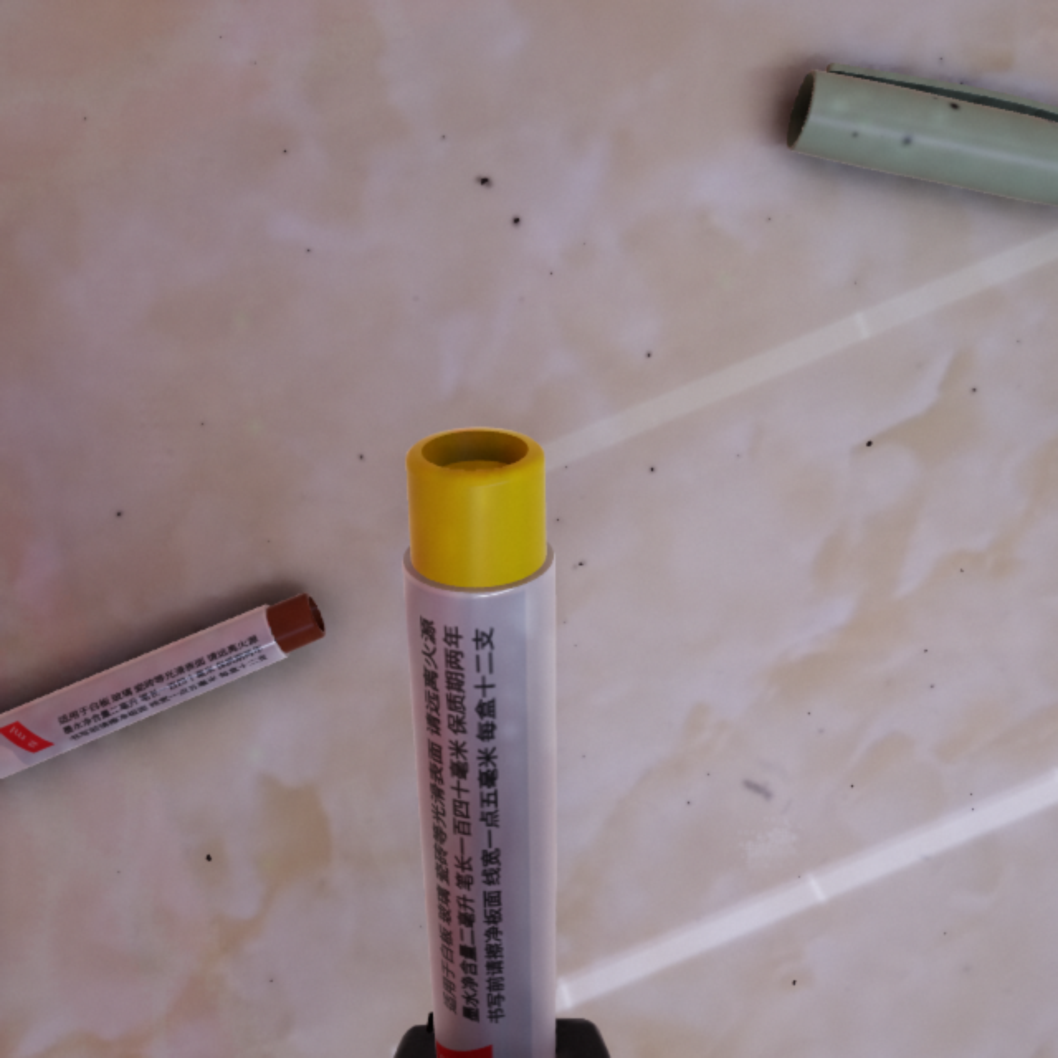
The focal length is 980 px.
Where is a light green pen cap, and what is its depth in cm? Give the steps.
Position in the image: (842, 126)
Opposite edges: (920, 178), (940, 81)
Span in pixels = √((940 - 920)² + (178 - 81)²) = 99 px
Physical span ≈ 1.7 cm
Depth = focal length · physical span / span in pixels = 980 · 1.7 / 99 = 16.8 cm
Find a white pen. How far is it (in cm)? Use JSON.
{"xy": [486, 600], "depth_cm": 6.0}
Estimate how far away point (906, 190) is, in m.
0.177
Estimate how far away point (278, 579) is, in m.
0.177
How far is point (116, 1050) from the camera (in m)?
0.183
